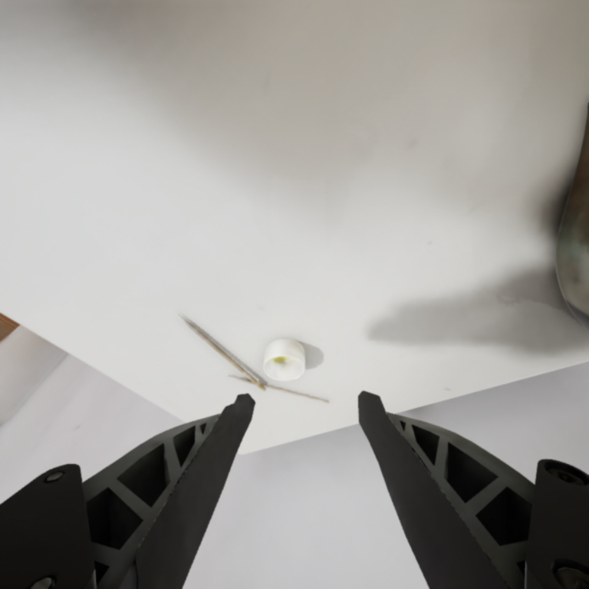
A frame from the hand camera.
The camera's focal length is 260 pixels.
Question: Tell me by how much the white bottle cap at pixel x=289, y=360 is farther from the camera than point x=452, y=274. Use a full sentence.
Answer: Subtracting the depth of point x=452, y=274 from that of the white bottle cap at pixel x=289, y=360 gives 49 mm.

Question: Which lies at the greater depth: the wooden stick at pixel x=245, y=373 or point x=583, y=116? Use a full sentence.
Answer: Ranking the wooden stick at pixel x=245, y=373 and point x=583, y=116 by depth, the farther comes out as the wooden stick at pixel x=245, y=373.

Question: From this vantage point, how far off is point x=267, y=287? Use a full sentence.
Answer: The distance from the camera to point x=267, y=287 is 170 mm.

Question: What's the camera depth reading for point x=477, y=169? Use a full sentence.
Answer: The estimated depth of point x=477, y=169 from the camera is 126 mm.

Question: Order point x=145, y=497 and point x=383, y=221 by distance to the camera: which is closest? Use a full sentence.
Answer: Point x=145, y=497 and point x=383, y=221 differ in depth, and the closer of them is point x=145, y=497.

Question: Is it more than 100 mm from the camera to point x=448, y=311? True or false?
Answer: true

